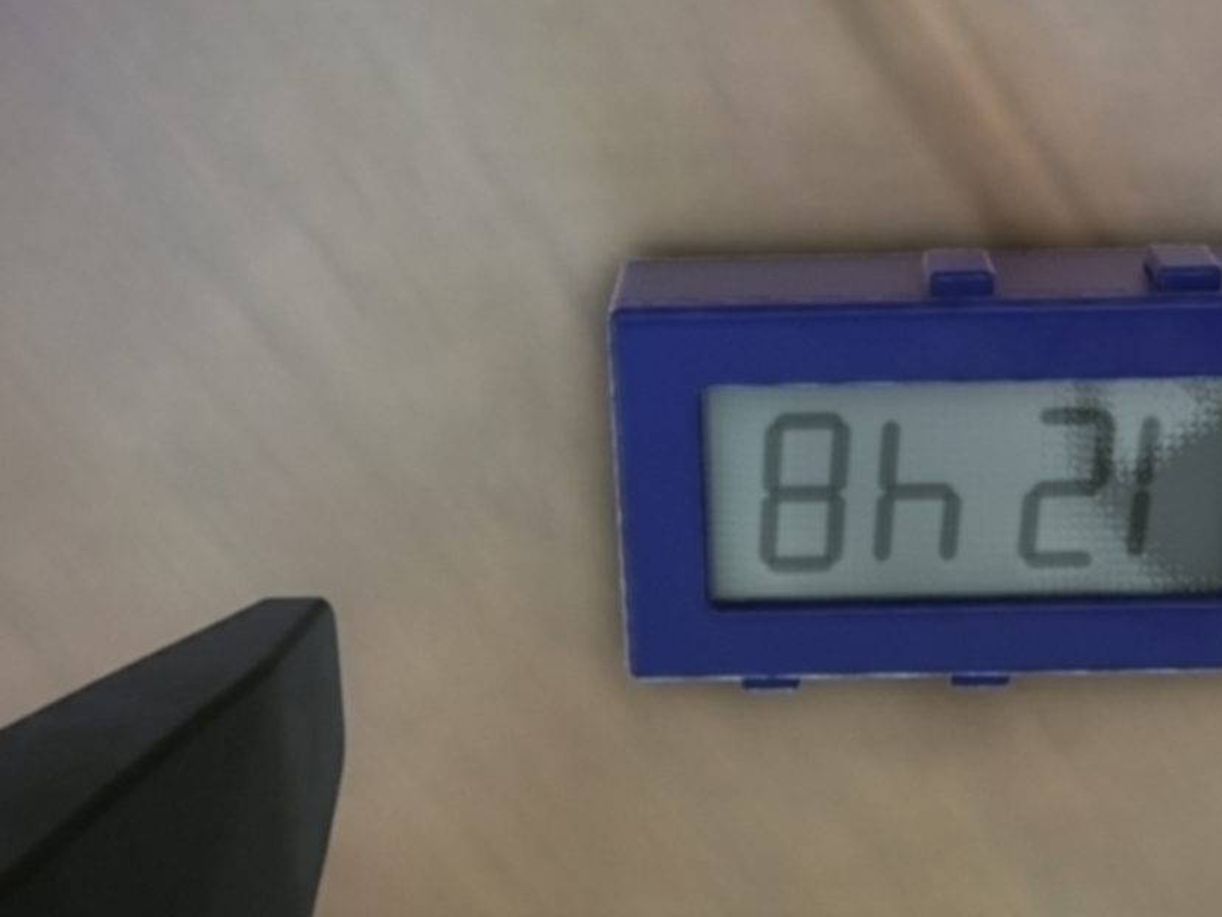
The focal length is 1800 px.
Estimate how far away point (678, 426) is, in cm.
14.5
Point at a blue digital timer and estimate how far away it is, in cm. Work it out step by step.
Pixel: (1053, 415)
Edge pixels: (976, 249), (985, 686)
Span in pixels = √((985 − 976)² + (686 − 249)²) = 437 px
Actual span ≈ 3.7 cm
Depth = focal length × actual span / span in pixels = 1800 × 3.7 / 437 = 15.2 cm
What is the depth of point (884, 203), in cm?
15.4
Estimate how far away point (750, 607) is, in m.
0.151
